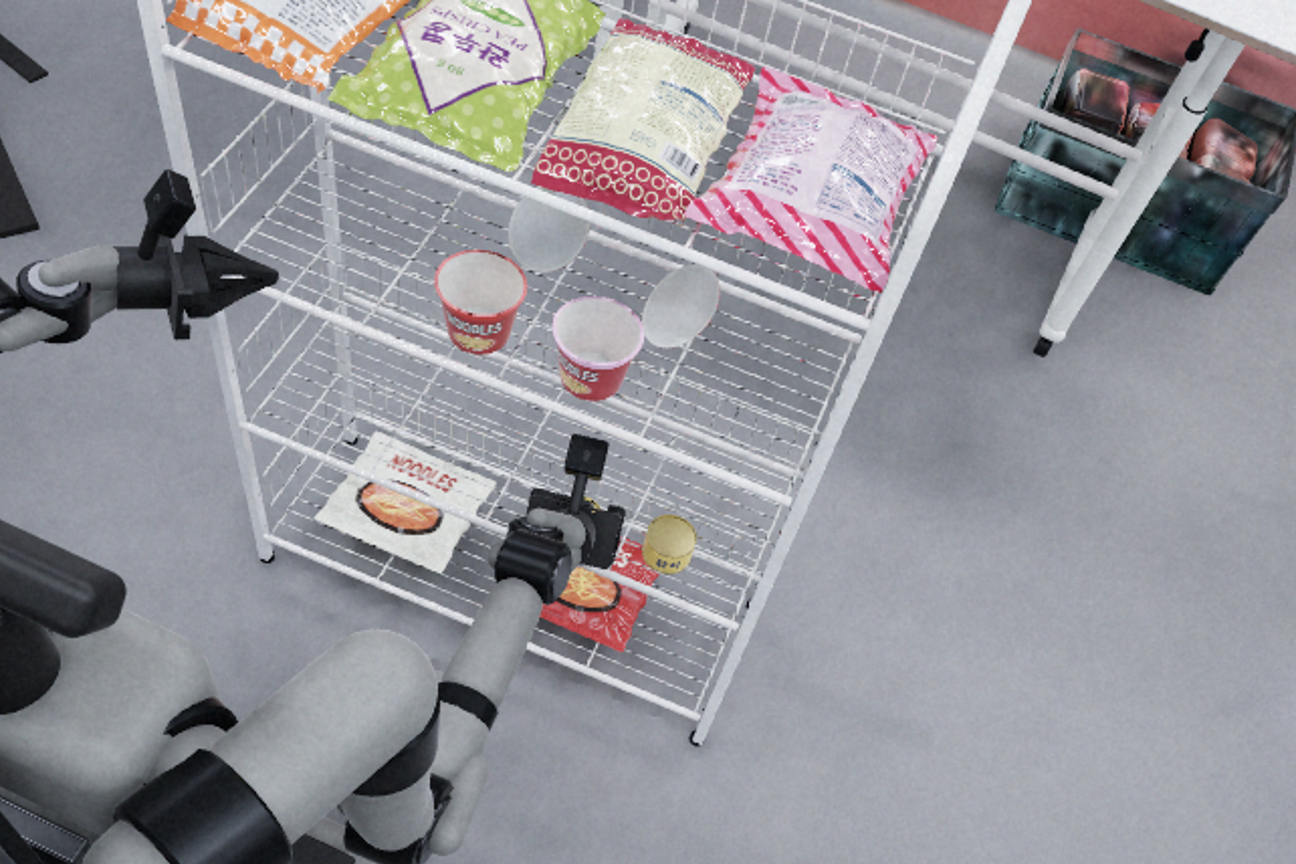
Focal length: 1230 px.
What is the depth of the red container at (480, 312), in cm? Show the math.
Physical size ~ 10.7 cm
Endpoints: (480, 250), (480, 354)
Apparent size = 354 - 250 = 104 px
Distance = focal length * physical size / apparent size = 1230 * 10.7 / 104 = 126.5 cm
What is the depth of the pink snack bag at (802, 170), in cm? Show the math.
Physical size ~ 15.3 cm
Endpoints: (737, 145), (897, 208)
Apparent size = sqrt((897 - 737)**2 + (208 - 145)**2) = 172 px
Distance = focal length * physical size / apparent size = 1230 * 15.3 / 172 = 109.4 cm
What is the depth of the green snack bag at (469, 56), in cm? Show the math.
Physical size ~ 15.3 cm
Endpoints: (403, 17), (542, 100)
Apparent size = sqrt((542 - 403)**2 + (100 - 17)**2) = 162 px
Distance = focal length * physical size / apparent size = 1230 * 15.3 / 162 = 116.2 cm
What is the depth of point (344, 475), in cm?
190.4
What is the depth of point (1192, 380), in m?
2.30
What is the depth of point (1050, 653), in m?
1.94
